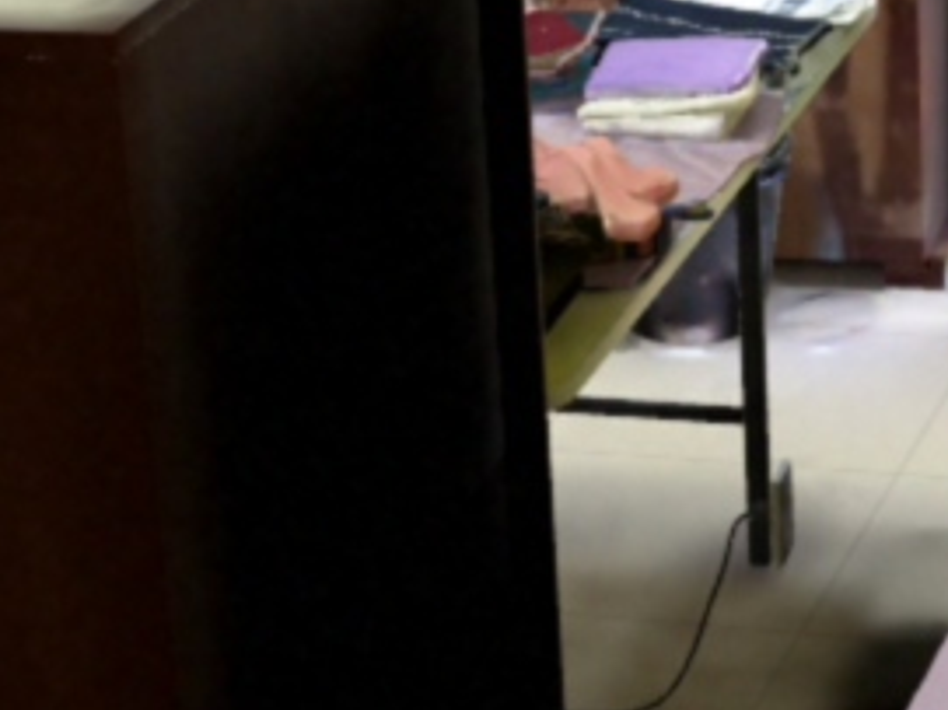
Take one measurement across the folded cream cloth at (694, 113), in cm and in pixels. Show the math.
Real span ~ 17.9 cm
Opposite edges: (606, 132), (751, 102)
Apparent span = sqrt((751 - 606)**2 + (132 - 102)**2) = 148 px
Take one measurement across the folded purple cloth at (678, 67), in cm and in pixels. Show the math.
Real span ~ 20.1 cm
Opposite edges: (591, 72), (758, 64)
Apparent span = sqrt((758 - 591)**2 + (72 - 64)**2) = 167 px
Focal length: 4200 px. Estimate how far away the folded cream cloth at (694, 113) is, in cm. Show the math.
Depth = focal length * real span / apparent span = 4200 * 17.9 / 148 = 508.0 cm
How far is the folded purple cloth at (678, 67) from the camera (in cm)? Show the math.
Depth = focal length * real span / apparent span = 4200 * 20.1 / 167 = 505.5 cm
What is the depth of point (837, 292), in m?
6.49
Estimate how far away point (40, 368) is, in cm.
325.9
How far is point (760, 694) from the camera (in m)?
5.17
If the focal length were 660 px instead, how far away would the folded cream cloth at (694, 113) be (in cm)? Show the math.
Depth = focal length * real span / apparent span = 660 * 17.9 / 148 = 79.8 cm
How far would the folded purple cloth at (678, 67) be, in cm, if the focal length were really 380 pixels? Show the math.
Depth = focal length * real span / apparent span = 380 * 20.1 / 167 = 45.7 cm
